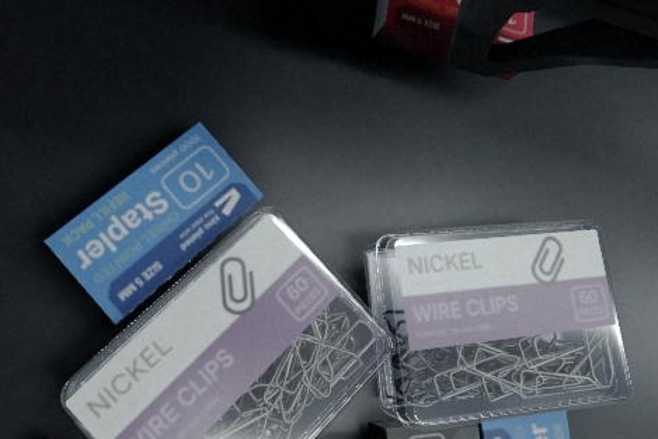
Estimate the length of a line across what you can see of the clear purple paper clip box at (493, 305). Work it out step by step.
Physical size ≈ 5.0 cm
Opposite edges: (482, 226), (509, 419)
Size in pixels = sqrt((509 - 482)^2 + (419 - 226)^2) = 195 px
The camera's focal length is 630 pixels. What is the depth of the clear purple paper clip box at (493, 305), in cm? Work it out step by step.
Depth = focal length * physical size / size in pixels = 630 * 5.0 / 195 = 16.2 cm
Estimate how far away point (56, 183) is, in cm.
17.3
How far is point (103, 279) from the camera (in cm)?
15.7
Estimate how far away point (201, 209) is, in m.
0.17
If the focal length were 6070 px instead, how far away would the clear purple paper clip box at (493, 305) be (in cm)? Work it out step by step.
Depth = focal length * physical size / size in pixels = 6070 * 5.0 / 195 = 155.6 cm
